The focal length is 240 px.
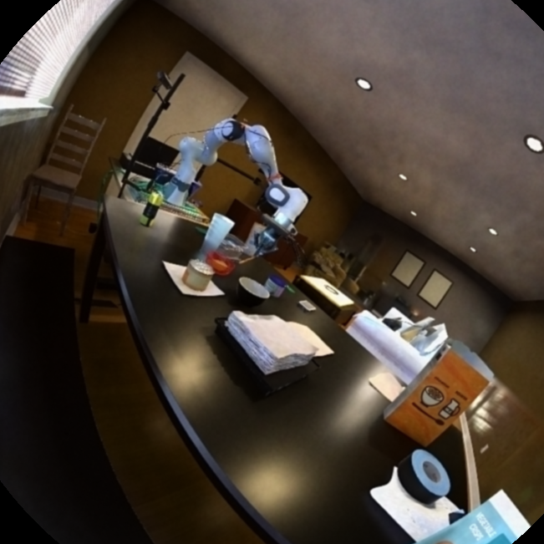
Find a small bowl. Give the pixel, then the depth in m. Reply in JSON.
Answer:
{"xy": [246, 292], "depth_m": 0.760}

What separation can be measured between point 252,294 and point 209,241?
35.2 cm

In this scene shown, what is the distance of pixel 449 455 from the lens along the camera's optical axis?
0.51 m

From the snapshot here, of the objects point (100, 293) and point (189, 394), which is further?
point (100, 293)

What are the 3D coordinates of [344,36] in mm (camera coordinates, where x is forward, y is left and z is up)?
(1095, -483, 1682)

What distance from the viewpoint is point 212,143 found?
1.14 metres

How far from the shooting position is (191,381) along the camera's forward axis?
1.315ft

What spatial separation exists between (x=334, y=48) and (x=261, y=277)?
1861 mm

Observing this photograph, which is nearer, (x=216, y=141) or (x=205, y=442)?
(x=205, y=442)

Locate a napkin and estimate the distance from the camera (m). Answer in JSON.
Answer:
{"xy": [385, 383], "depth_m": 0.809}

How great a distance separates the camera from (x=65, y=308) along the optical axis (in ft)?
2.06

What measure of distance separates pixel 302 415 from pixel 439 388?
40.5 cm

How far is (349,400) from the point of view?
1.972 feet

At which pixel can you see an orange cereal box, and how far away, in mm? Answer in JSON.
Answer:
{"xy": [448, 375], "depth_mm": 504}

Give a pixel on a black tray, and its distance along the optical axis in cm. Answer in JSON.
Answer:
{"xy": [262, 378], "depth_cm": 46.0}

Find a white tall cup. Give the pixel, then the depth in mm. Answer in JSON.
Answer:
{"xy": [221, 226], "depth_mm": 946}

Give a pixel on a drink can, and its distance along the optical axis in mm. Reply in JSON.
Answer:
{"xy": [152, 204], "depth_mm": 858}

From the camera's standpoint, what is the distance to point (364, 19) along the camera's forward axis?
0.84 m

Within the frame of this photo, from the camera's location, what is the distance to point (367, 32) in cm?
94.2

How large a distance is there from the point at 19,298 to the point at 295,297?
1.18 m

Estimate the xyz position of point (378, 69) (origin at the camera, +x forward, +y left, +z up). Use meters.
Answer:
(1.277, -0.782, 1.552)

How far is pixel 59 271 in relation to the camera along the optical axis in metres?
0.73
